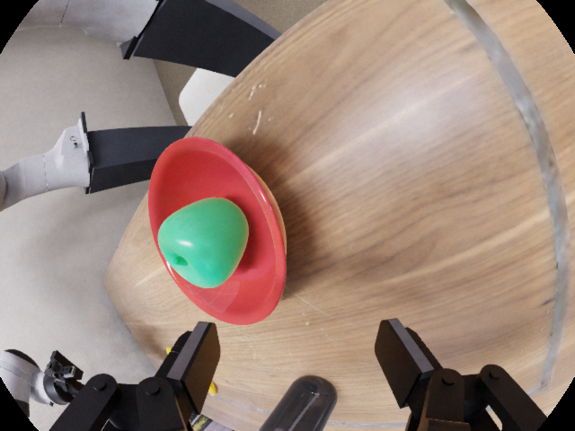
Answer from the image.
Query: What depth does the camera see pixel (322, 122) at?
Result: 15.4 cm
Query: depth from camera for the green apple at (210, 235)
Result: 14.9 cm
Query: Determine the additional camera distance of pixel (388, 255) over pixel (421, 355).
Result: 9.5 cm
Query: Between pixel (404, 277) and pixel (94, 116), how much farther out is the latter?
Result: 79.2 cm
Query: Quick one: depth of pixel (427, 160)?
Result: 12.6 cm
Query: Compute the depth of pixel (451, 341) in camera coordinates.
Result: 14.2 cm
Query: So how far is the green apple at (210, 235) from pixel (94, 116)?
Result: 152.0 cm
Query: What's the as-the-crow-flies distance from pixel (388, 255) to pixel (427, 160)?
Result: 7.4 cm
